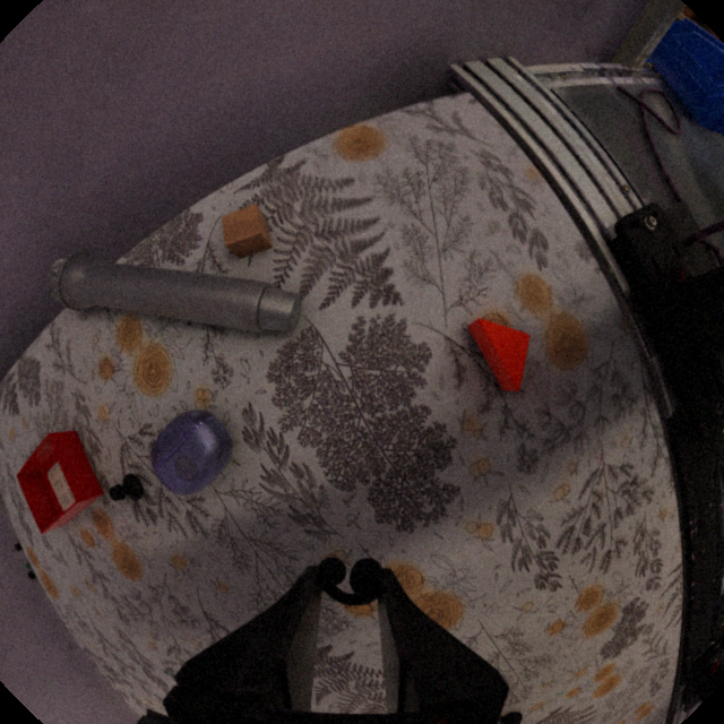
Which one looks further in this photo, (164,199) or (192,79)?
(164,199)

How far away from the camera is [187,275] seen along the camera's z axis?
0.19 metres

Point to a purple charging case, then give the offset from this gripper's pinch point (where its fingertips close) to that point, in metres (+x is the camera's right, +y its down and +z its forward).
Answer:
[184,447], offset (-0.106, -0.045, 0.066)

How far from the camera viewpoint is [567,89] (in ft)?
0.71

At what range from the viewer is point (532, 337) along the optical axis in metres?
0.20

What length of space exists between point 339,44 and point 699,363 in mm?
383

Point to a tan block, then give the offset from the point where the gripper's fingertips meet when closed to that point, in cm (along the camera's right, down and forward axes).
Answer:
(243, 225), offset (-7.2, -18.7, 7.8)

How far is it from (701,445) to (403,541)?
0.29 meters

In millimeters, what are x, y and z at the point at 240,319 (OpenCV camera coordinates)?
(-72, -25, 188)

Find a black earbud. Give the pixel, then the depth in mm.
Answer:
(369, 583), 105 mm

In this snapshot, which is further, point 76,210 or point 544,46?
point 544,46

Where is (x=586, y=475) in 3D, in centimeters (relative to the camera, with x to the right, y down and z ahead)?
(16.4, 8.3, 19.5)

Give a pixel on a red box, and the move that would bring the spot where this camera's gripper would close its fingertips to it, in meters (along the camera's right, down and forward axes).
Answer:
(72, 489), offset (-0.228, 0.004, 0.065)

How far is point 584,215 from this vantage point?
0.689 feet

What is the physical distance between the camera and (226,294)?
184mm

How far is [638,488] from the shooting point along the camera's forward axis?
19.0cm

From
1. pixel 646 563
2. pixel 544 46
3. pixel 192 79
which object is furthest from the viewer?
pixel 544 46

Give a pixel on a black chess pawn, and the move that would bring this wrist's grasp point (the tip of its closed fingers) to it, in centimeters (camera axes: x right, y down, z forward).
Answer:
(134, 485), offset (-17.4, -0.1, 8.8)

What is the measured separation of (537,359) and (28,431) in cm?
48.6

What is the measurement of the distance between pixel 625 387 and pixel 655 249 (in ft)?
0.38

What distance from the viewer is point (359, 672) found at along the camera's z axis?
191 millimetres

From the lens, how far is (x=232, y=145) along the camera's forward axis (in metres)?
0.23
